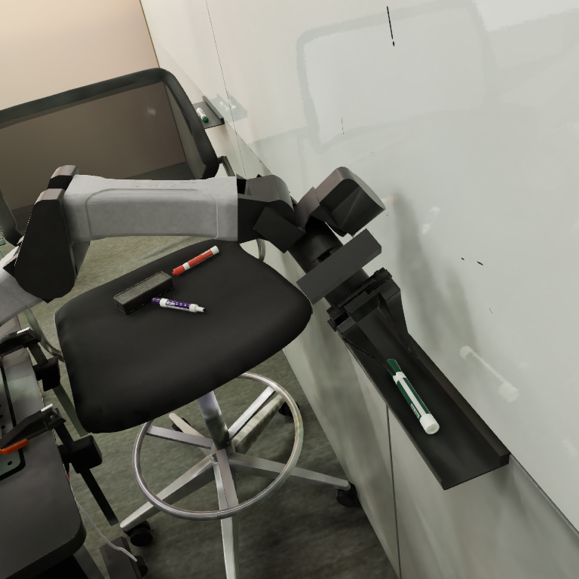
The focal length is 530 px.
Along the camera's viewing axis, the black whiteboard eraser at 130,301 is 1126 mm out.
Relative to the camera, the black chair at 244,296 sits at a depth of 1109 mm.
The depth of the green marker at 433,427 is 613 mm.
